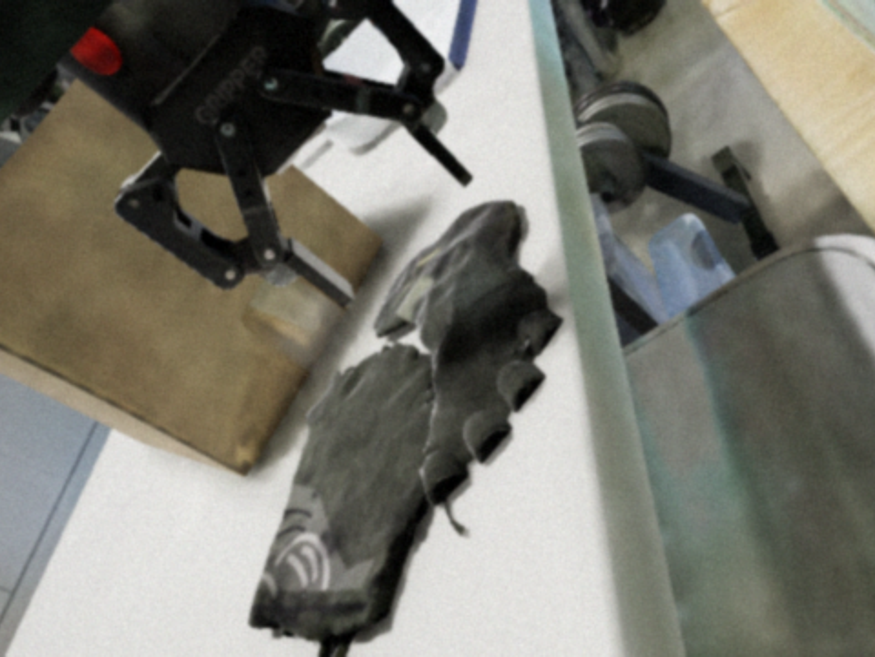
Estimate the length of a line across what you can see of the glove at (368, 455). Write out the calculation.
Actual size ≈ 15.9 cm
Opposite edges: (315, 640), (402, 343)
Size in the image = √((402 − 315)² + (640 − 343)²) = 309 px
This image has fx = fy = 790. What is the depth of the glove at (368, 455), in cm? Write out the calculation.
Depth = focal length × actual size / size in the image = 790 × 15.9 / 309 = 40.7 cm
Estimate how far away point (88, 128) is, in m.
0.455
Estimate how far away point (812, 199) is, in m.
1.606
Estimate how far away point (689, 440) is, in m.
0.609
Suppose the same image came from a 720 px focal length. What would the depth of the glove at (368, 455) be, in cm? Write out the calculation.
Depth = focal length × actual size / size in the image = 720 × 15.9 / 309 = 37.0 cm
